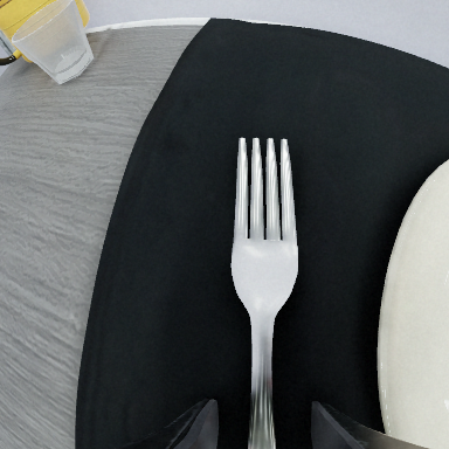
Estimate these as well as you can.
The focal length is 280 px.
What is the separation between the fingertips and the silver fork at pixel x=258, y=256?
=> Approx. 57 millimeters
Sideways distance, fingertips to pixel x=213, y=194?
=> Left by 24 millimeters
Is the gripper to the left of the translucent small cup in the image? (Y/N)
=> N
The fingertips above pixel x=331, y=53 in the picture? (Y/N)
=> N
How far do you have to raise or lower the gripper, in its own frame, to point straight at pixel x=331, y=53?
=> Up by 146 millimeters
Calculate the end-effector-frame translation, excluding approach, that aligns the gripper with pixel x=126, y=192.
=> Left by 69 millimeters, up by 64 millimeters
